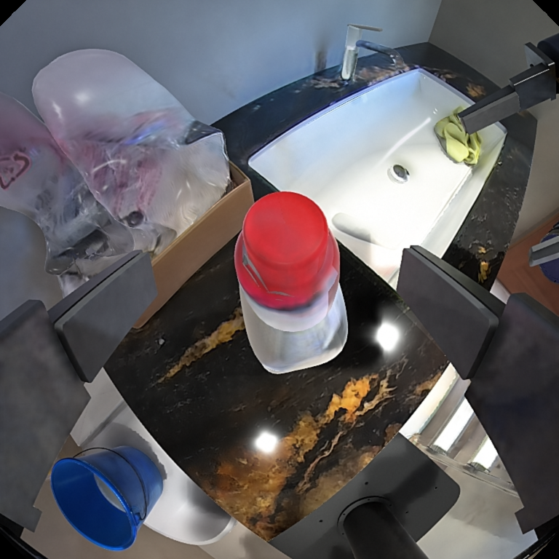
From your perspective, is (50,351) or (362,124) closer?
(50,351)

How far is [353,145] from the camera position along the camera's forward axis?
526mm

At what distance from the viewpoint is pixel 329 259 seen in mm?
78

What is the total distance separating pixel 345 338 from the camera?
5.36 inches

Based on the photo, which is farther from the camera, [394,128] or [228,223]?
[394,128]

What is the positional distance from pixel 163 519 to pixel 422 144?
137.3cm

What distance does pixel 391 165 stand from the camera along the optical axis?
0.556m

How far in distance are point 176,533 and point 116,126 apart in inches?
39.31

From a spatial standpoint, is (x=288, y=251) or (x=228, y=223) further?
(x=228, y=223)

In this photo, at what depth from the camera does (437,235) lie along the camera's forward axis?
47.3 cm

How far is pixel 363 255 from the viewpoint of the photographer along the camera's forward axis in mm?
484

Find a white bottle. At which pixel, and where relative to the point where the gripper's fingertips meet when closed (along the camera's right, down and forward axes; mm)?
(266, 339), offset (-4, 28, 20)

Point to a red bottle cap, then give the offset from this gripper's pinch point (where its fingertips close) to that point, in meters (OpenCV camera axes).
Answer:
[300, 233], offset (0.007, -0.009, -0.023)

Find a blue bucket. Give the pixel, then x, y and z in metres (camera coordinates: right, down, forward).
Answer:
(113,485), at (-0.353, 0.440, 0.348)

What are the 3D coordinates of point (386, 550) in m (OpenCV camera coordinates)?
(0.245, 0.623, 0.323)

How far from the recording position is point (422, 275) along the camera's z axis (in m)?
0.071

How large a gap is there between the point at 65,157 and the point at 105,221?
0.317 ft

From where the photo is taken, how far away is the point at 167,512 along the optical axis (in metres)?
0.508

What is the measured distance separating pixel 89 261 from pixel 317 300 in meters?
0.305

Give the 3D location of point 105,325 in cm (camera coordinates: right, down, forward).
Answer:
(-4.6, 1.2, 5.8)
